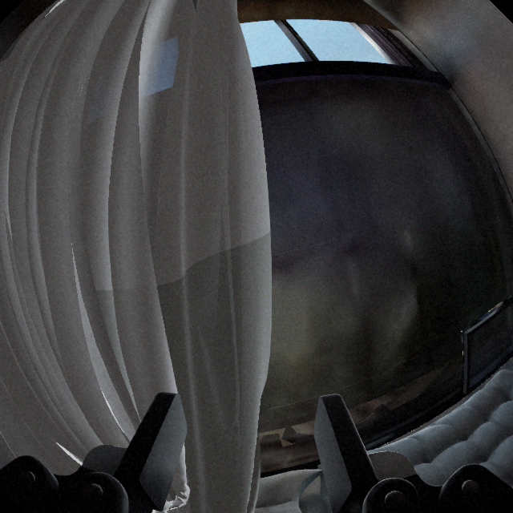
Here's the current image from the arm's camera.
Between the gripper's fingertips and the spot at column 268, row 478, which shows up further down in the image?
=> In the image, the spot at column 268, row 478 appears further down.
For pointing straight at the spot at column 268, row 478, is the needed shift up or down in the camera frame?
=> It's down.
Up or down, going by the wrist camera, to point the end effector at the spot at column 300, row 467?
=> Down from the camera's view.
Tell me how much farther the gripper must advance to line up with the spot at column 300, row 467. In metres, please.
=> 0.196m more.
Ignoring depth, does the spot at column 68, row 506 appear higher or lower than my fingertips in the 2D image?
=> In the 2D image, the spot at column 68, row 506 appears lower than the fingertips.
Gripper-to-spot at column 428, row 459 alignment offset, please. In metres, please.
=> About 0.260m right and 0.265m down.
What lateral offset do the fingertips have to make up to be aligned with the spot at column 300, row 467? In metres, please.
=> Maybe 0.088m right.
